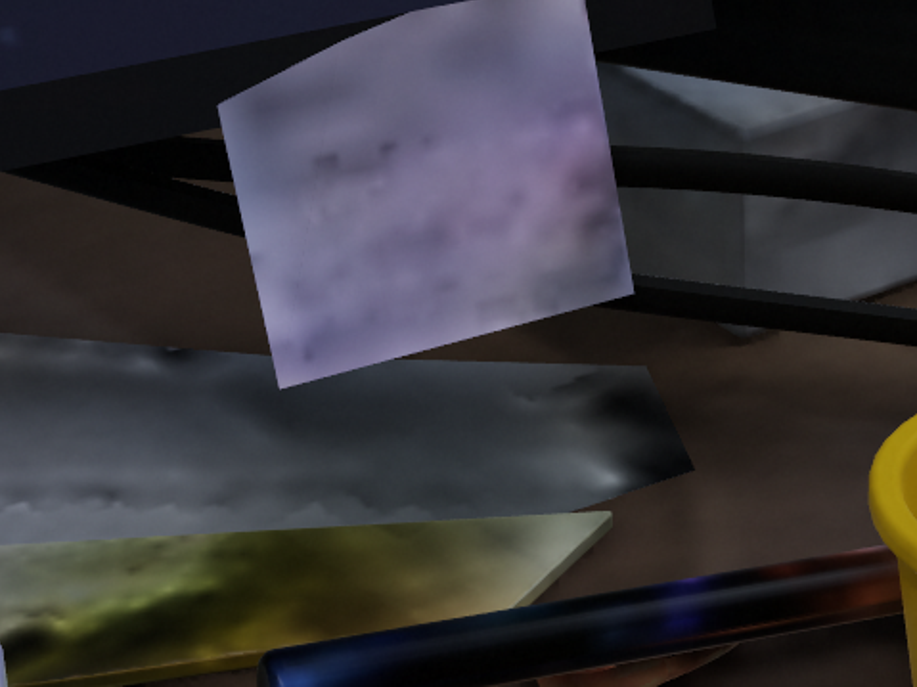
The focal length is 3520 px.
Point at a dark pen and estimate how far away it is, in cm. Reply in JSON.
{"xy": [506, 647], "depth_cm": 71.0}
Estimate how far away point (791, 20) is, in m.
0.801
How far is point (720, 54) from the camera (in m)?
0.806
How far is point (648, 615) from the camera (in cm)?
72.3
